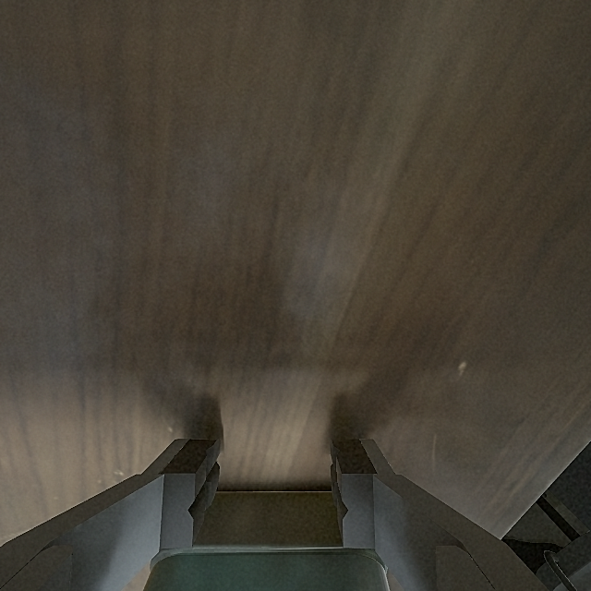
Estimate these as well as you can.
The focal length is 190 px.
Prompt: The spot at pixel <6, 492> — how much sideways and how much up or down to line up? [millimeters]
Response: Left by 114 millimetres, down by 24 millimetres

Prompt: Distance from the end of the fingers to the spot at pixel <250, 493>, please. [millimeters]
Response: 26 millimetres

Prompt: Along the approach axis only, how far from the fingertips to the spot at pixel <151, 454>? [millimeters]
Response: 6 millimetres

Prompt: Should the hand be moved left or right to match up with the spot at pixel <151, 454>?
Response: Left

